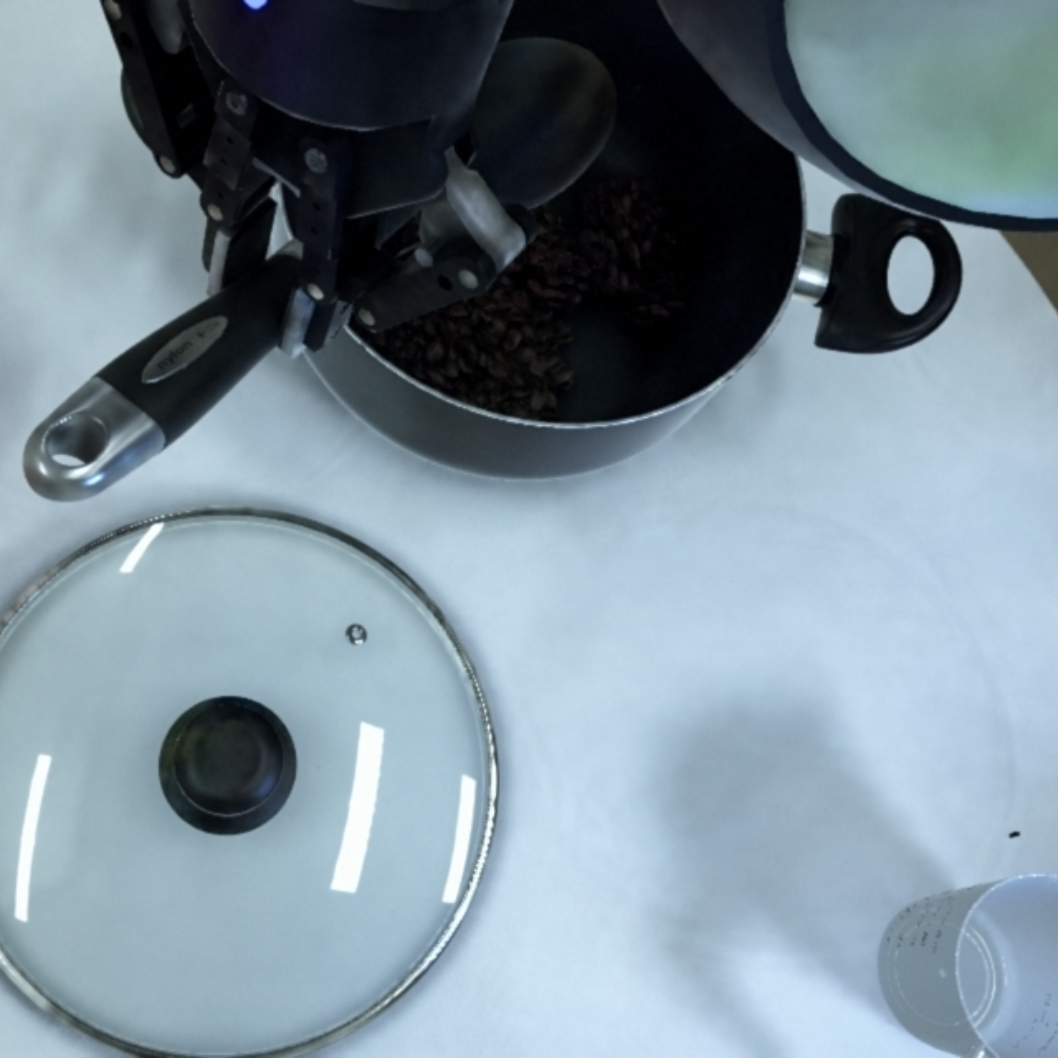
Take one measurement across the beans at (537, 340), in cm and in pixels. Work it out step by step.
True span ≈ 4.4 cm
Edge pixels: (486, 342), (570, 339)
Span in the image = √((570 - 486)² + (342 - 339)²) = 84 px
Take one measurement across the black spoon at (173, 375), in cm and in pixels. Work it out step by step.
True span ≈ 2.9 cm
Edge pixels: (145, 337), (204, 416)
Span in the image = √((204 - 145)² + (416 - 337)²) = 99 px
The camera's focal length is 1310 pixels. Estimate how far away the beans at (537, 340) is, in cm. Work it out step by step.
Depth = focal length × true span / span in the image = 1310 × 4.4 / 84 = 68.6 cm
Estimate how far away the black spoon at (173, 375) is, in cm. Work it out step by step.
Depth = focal length × true span / span in the image = 1310 × 2.9 / 99 = 38.4 cm
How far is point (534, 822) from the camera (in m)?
0.608
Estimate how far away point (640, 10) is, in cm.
63.9
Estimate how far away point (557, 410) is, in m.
0.668
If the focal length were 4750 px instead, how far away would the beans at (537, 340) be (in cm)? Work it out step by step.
Depth = focal length × true span / span in the image = 4750 × 4.4 / 84 = 248.8 cm
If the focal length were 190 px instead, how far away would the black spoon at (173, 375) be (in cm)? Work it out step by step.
Depth = focal length × true span / span in the image = 190 × 2.9 / 99 = 5.6 cm
